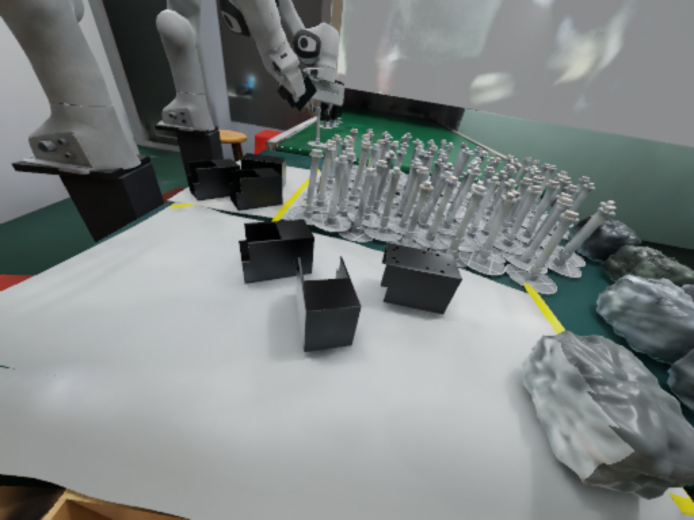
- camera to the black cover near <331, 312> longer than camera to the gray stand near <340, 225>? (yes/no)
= no
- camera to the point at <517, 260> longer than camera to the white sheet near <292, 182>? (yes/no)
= no
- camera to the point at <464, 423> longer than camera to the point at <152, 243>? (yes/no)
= no
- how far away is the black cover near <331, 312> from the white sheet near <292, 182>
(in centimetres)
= 60.3
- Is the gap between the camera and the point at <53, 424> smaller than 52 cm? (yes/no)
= yes
